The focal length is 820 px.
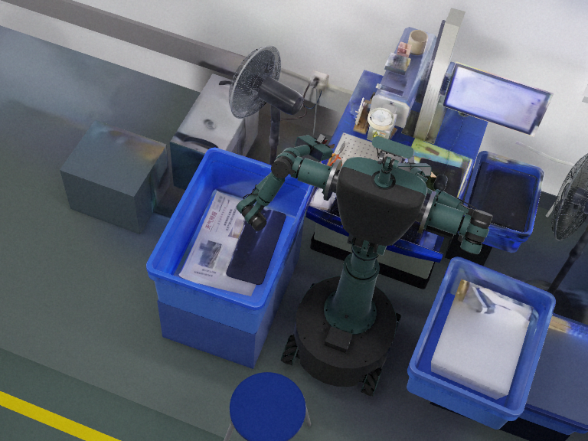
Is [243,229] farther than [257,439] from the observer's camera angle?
Yes

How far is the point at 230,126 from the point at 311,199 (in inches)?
30.60

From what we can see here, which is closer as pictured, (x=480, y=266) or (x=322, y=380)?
(x=480, y=266)

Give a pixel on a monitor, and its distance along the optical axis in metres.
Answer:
[477,93], 3.647 metres

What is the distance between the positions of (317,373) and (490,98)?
4.883ft

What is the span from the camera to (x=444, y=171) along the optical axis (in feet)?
12.60

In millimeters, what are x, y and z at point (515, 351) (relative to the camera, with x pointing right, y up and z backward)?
(952, -561, -3540)

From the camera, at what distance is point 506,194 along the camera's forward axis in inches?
156.40

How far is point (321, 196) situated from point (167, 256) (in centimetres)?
76.1

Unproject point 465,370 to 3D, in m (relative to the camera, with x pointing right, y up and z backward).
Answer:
(0.721, -0.634, -3.476)

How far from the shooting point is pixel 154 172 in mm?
4282

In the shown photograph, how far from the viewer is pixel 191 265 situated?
387.3cm

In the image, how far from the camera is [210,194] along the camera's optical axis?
4.10m

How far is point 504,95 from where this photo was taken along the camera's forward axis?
3593mm

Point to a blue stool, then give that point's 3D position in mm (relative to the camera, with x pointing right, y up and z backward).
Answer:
[279,419], at (-62, -823, -3417)

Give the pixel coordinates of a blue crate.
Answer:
[166, 269]

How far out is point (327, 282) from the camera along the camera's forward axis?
13.117 feet

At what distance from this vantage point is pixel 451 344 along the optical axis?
3542 mm

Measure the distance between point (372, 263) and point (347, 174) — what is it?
1.848 feet

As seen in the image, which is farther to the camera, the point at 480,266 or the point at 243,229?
the point at 243,229
